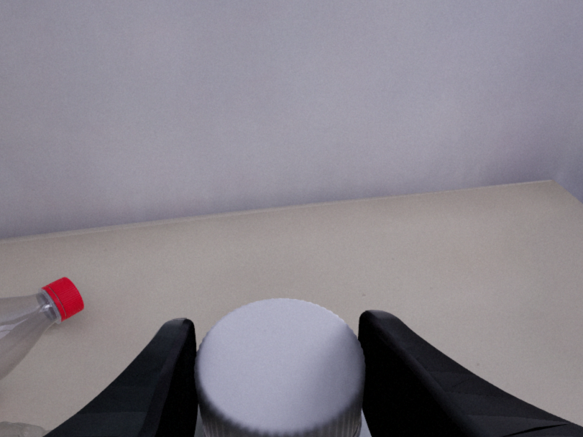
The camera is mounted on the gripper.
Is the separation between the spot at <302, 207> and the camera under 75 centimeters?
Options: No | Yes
Yes

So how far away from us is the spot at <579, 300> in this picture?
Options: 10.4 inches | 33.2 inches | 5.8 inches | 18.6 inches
18.6 inches

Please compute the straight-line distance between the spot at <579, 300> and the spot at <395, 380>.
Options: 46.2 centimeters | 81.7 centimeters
46.2 centimeters

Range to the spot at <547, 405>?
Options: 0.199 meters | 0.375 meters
0.375 meters

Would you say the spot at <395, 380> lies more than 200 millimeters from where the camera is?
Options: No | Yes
No

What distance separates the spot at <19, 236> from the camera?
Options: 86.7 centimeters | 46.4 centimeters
46.4 centimeters

